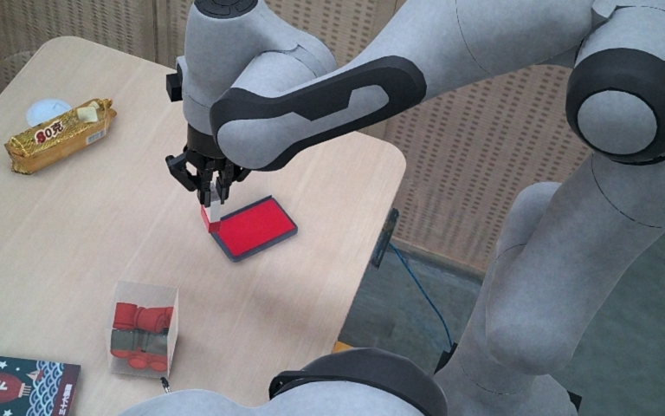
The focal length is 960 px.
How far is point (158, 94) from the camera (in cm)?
169.9
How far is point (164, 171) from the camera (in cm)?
158.8
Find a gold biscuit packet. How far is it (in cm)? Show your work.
Location: (87, 119)
Opposite edges: (10, 160), (115, 111)
Span in pixels = √((115 - 10)² + (160 - 111)²) = 116 px
Physical span ≈ 20.0 cm
Distance from the camera = focal length · physical span / span in pixels = 960 · 20.0 / 116 = 165.5 cm
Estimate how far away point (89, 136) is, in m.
1.58
